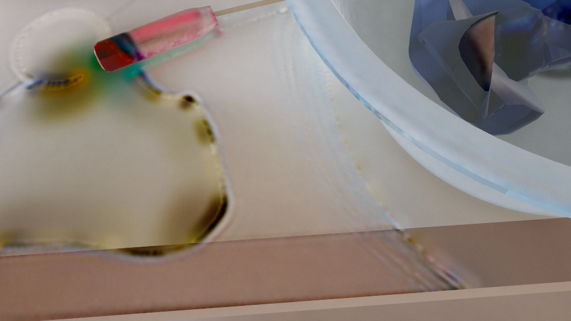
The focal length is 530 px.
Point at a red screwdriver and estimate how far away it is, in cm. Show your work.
Pixel: (192, 28)
Endpoints: (183, 9), (195, 39)
Size in pixels = sqrt((195 - 183)**2 + (39 - 9)**2) = 32 px
Real size ~ 1.9 cm
Depth = focal length * real size / size in pixels = 530 * 1.9 / 32 = 31.5 cm
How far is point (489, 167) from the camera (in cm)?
16.1
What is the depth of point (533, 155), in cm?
16.1
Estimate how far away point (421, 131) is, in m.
0.168
